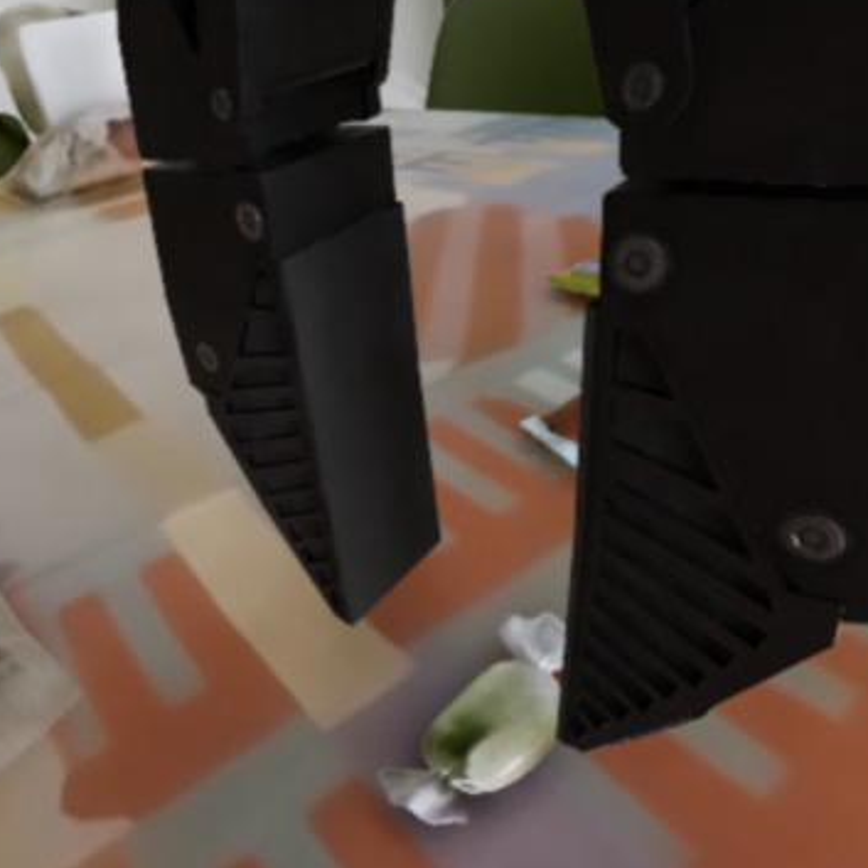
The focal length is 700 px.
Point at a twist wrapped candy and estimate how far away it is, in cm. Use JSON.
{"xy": [493, 743], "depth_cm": 12.5}
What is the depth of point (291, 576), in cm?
18.7
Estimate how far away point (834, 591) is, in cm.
6.1
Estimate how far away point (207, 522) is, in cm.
21.2
